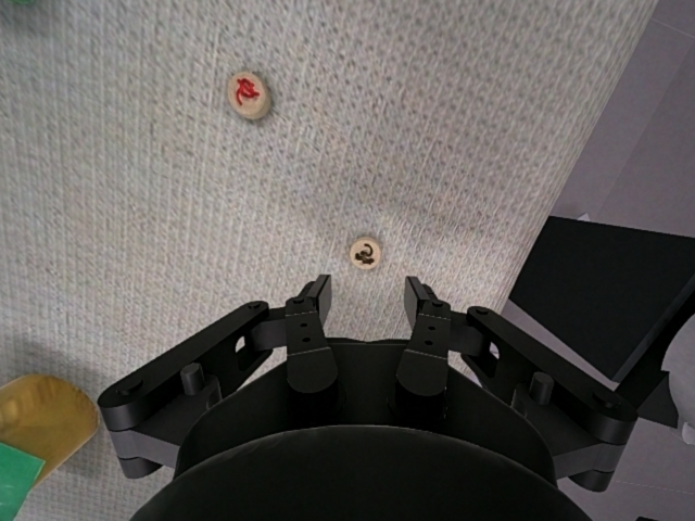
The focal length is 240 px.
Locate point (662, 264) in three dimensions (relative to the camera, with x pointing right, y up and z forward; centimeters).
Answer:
(28.2, -0.5, 19.2)

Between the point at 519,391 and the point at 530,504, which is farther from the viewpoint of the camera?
the point at 519,391

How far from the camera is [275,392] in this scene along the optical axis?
6.6cm

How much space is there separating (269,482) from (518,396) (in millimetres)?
76

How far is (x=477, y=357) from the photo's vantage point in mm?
102

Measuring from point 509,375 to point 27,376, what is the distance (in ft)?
1.311

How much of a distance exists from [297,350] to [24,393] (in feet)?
1.055

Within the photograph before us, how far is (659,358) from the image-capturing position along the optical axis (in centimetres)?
18.2

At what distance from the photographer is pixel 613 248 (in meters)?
0.237

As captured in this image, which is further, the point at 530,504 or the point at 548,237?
the point at 548,237

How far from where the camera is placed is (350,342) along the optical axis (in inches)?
3.44

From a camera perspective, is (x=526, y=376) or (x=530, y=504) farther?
(x=526, y=376)

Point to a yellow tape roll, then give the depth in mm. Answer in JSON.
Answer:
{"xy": [35, 406], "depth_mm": 231}

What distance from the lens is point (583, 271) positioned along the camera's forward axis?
26.1cm

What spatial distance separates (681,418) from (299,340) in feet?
1.114

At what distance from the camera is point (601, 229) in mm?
256

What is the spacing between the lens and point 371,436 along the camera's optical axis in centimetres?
2.6

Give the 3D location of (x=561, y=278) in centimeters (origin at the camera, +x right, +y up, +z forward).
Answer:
(27.6, -2.5, 28.7)
